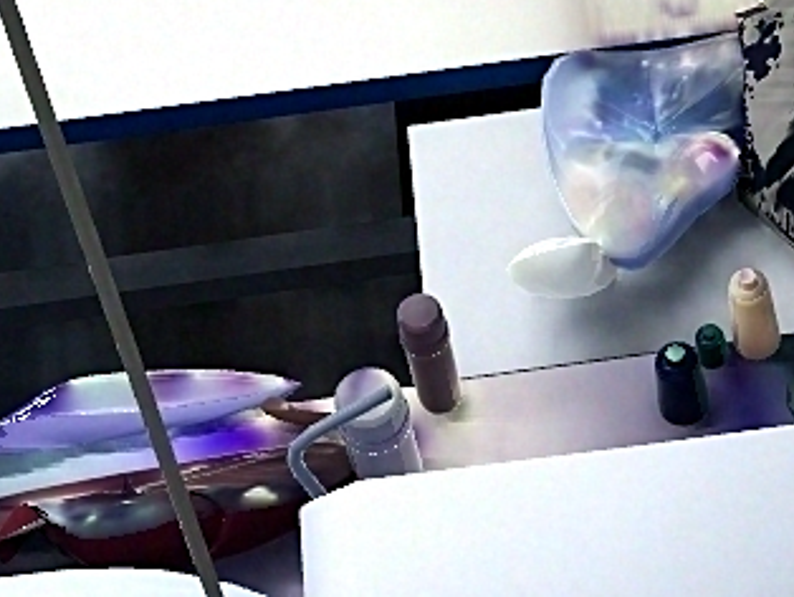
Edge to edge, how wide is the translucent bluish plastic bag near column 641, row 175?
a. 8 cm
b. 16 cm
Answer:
b
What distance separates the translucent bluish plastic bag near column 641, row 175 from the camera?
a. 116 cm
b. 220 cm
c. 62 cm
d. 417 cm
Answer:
d
